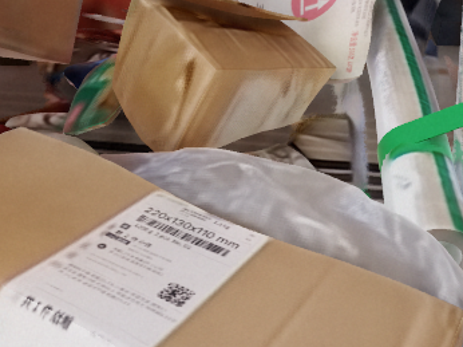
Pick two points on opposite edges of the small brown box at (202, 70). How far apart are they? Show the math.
Actual size ≈ 18.4 cm
Endpoints: (115, 62), (325, 83)
Apparent size = √((325 − 115)² + (83 − 62)²) = 211 px
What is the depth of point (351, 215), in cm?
32.8
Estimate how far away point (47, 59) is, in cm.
51.0
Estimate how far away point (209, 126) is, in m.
0.426
